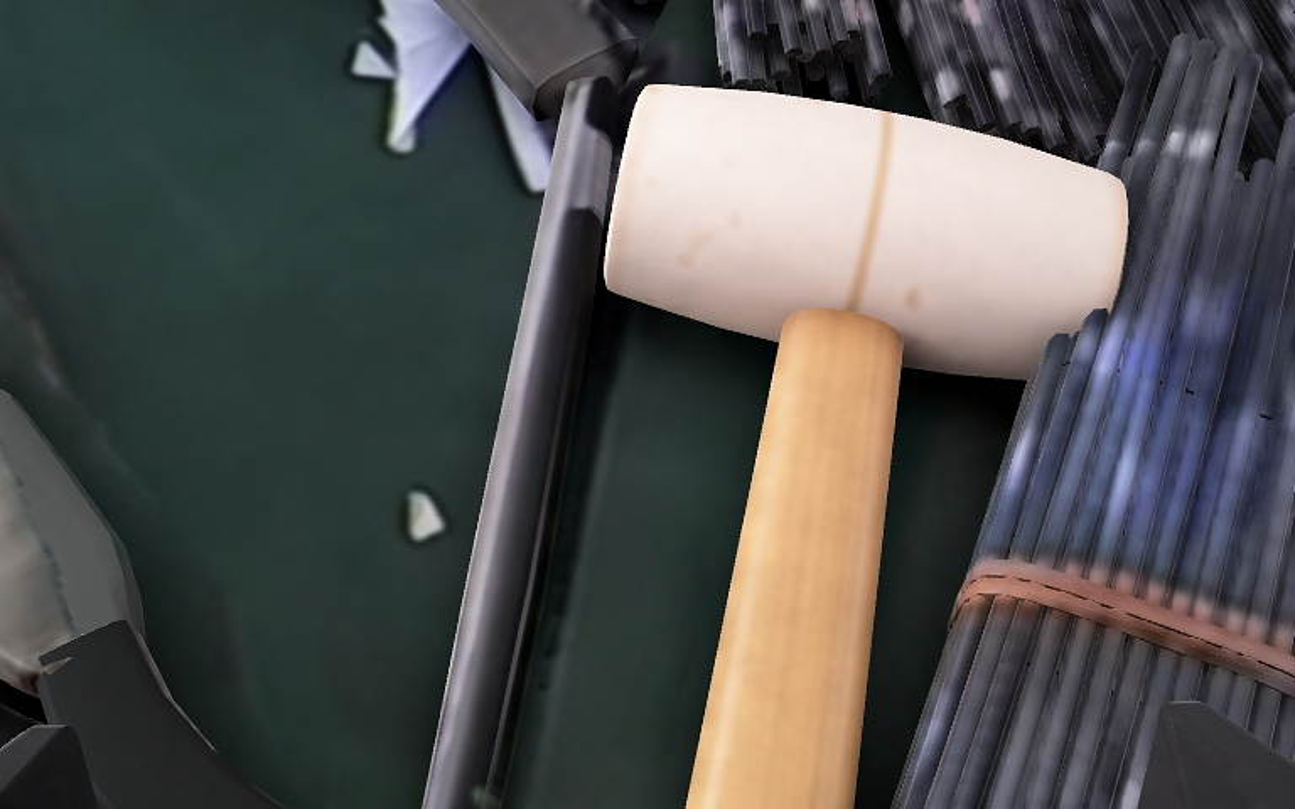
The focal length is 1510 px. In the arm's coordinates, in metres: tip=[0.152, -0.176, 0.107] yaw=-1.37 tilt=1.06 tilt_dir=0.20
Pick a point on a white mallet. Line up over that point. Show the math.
White mallet: at (768, 184)
Going straight down, the gripper lands: below the image
Offset right in the image ≈ 0.025 m
Offset up in the image ≈ 0.122 m
Image right, in the arm's axes = (cos(yaw), sin(yaw)) = (cos(-1.37), sin(-1.37)) = (0.199, -0.980)
Image up, in the arm's axes = (-sin(yaw), cos(yaw)) = (0.980, 0.199)
Move = offset right × image right + offset up × image up = 0.025 × (0.199, -0.980) + 0.122 × (0.980, 0.199) = (0.125, 0.000) m
New position = tip + move = (0.152, -0.176) + (0.125, 0.000) = (0.277, -0.176) m
Distance to move = √(0.125² + 0.000²) = 0.125 m
Lined up to begin with (within 0.02 m)? 0.125 ≥ 0.02, so no
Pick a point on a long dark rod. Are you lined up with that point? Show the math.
Long dark rod: at (461, 755)
Going straight down, the gripper lands: below the image
Offset right in the image ≈ -0.027 m
Offset up in the image ≈ 0.038 m
Image right, in the arm's axes = (cos(yaw), sin(yaw)) = (cos(-1.37), sin(-1.37)) = (0.199, -0.980)
Image up, in the arm's axes = (-sin(yaw), cos(yaw)) = (0.980, 0.199)
Move = offset right × image right + offset up × image up = -0.027 × (0.199, -0.980) + 0.038 × (0.980, 0.199) = (0.032, 0.034) m
New position = tip + move = (0.152, -0.176) + (0.032, 0.034) = (0.184, -0.142) m
Distance to move = √(0.032² + 0.034²) = 0.047 m
Lined up (within 0.02 m)? 0.047 ≥ 0.02, so no
